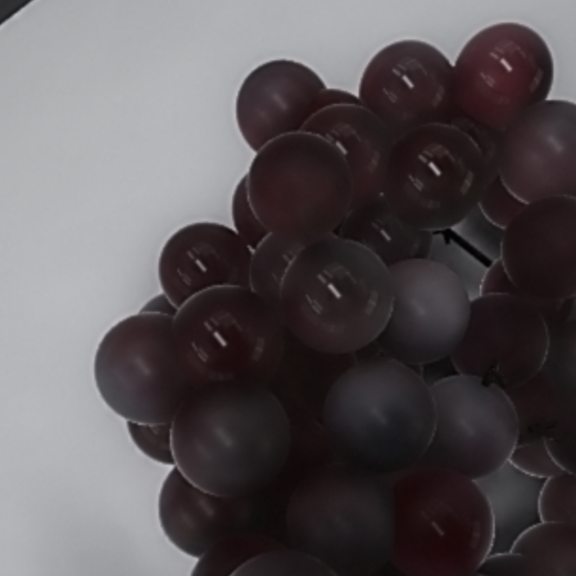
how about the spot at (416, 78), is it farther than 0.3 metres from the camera no
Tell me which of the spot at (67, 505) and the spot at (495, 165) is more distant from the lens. the spot at (67, 505)
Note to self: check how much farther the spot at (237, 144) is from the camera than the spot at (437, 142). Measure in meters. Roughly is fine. 0.06 metres farther.
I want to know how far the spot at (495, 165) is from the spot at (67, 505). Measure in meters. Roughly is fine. My estimate is 0.12 metres.
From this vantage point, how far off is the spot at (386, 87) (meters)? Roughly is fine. Estimated at 0.13 metres.
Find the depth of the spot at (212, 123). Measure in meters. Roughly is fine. The spot at (212, 123) sits about 0.18 metres away.
